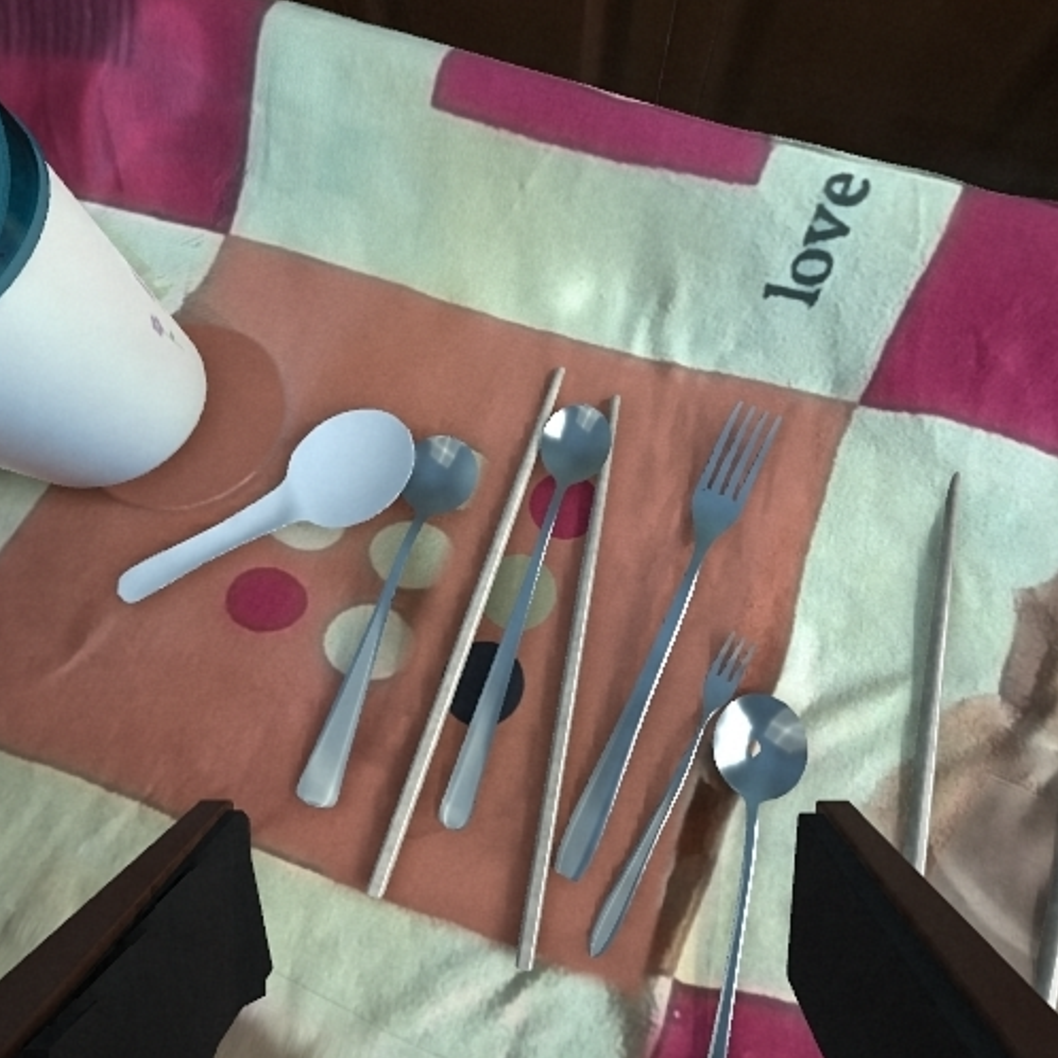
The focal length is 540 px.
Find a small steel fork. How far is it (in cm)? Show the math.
Location: (606, 929)
Edge pixels: (589, 953), (743, 637)
Span in pixels = sqrt((743 - 589)**2 + (953 - 637)**2) = 352 px
True span ~ 14.0 cm
Depth = focal length * true span / span in pixels = 540 * 14.0 / 352 = 21.5 cm
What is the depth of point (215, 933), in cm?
6.5
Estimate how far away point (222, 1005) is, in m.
0.066
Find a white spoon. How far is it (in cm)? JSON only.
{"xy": [319, 481], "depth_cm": 26.4}
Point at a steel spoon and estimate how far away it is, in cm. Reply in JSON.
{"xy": [449, 468], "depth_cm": 26.7}
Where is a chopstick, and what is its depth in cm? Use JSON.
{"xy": [931, 721], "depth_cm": 23.0}
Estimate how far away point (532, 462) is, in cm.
26.5
